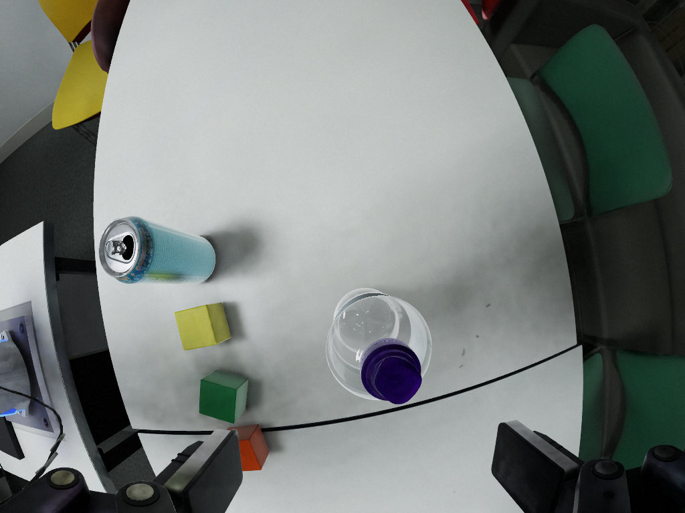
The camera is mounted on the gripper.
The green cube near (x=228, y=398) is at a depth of 32.5 centimeters.
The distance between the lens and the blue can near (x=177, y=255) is 28.2 centimeters.
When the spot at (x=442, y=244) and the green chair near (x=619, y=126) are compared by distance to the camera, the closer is the spot at (x=442, y=244).
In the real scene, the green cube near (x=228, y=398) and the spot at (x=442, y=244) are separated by 33.6 centimeters, point to point.
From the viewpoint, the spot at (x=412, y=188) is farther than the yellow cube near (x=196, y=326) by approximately 6.1 centimeters.
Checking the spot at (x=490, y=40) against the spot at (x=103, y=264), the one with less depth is the spot at (x=103, y=264).
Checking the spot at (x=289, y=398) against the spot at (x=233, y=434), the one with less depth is the spot at (x=233, y=434).
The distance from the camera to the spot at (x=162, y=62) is 42.0 centimeters.
